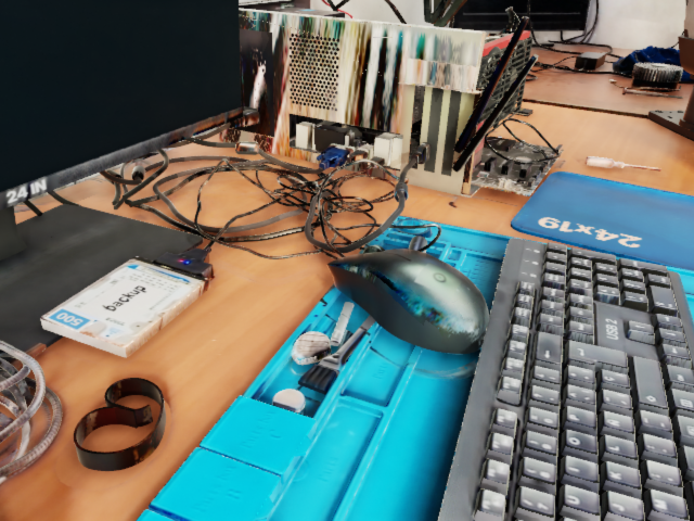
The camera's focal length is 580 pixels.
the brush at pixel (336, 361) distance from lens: 372 mm
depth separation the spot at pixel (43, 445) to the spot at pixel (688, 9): 514 mm
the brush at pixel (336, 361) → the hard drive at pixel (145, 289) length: 165 mm
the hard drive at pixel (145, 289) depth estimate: 437 mm
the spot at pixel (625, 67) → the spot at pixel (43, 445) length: 1343 mm
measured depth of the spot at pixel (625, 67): 1282 mm
